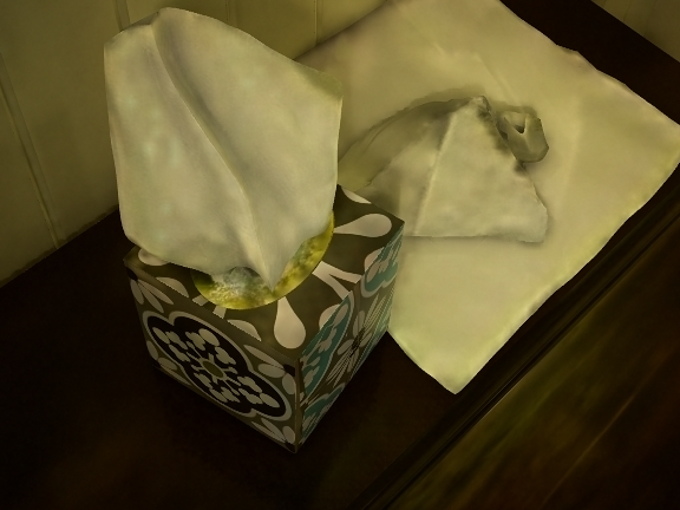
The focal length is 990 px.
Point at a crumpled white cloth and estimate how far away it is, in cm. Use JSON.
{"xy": [398, 164], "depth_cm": 71.0}
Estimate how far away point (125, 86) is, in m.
0.46
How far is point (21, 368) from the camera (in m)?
0.63
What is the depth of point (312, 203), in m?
0.53
